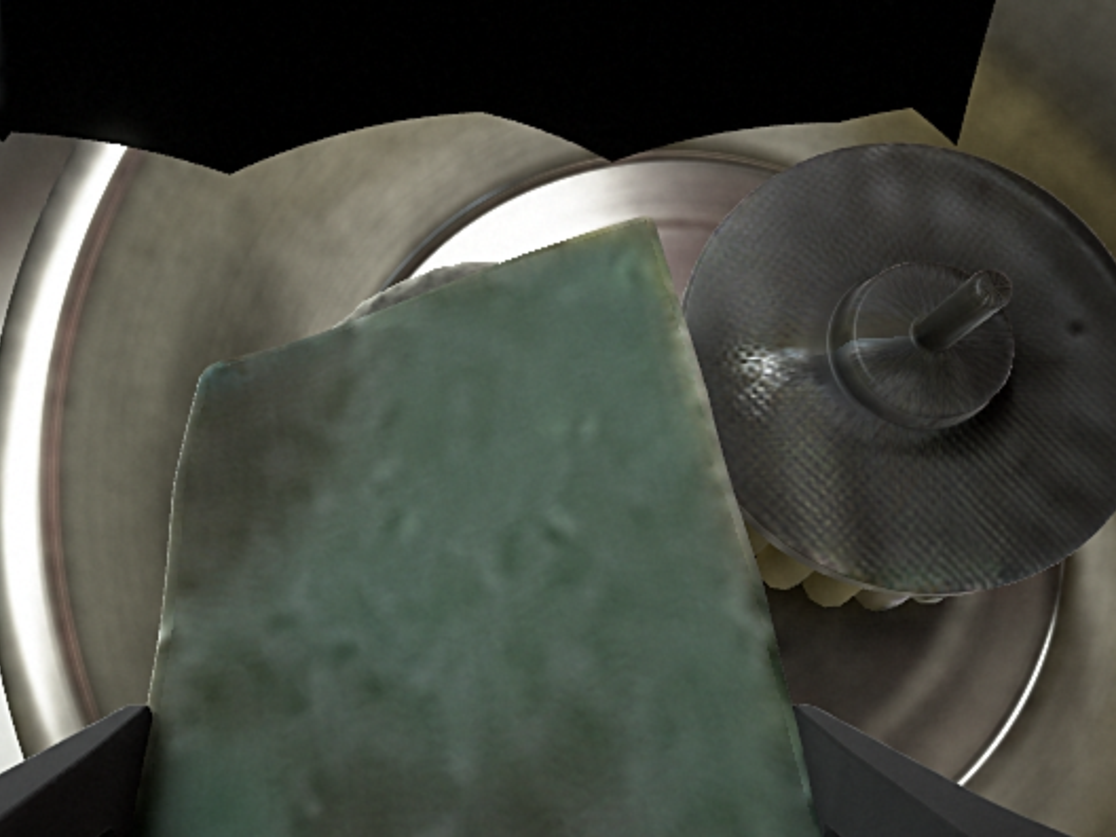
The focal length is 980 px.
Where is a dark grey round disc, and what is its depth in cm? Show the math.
Location: (861, 343)
Edge pixels: (865, 144), (990, 589)
Span in the image = sqrt((990 - 865)^2 + (589 - 144)^2) = 462 px
Physical span ≈ 9.2 cm
Depth = focal length * physical span / span in the image = 980 * 9.2 / 462 = 19.5 cm
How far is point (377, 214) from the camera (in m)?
0.235
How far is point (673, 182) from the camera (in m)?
0.255
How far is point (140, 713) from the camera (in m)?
0.115
